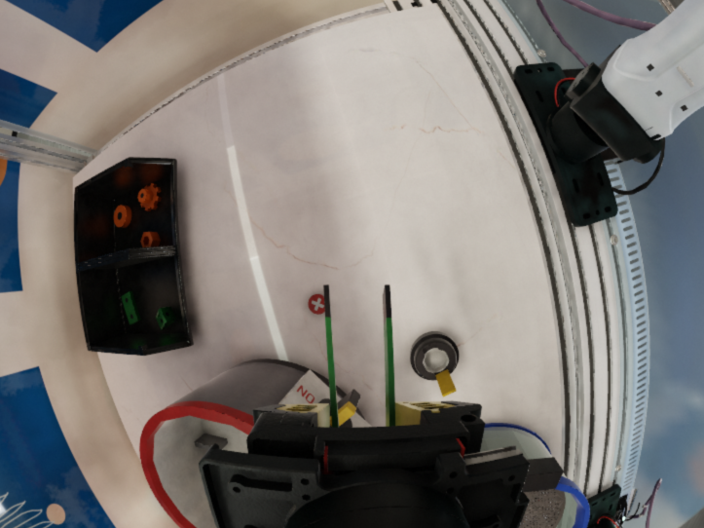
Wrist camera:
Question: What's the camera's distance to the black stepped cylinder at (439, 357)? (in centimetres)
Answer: 30.2

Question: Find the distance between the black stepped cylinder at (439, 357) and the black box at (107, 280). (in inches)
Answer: 18.6

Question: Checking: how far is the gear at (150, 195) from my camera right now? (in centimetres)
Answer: 35.3

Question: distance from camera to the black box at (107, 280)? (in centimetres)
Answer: 36.4

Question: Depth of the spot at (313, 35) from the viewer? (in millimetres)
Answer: 330

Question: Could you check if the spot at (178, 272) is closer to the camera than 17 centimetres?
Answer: No.

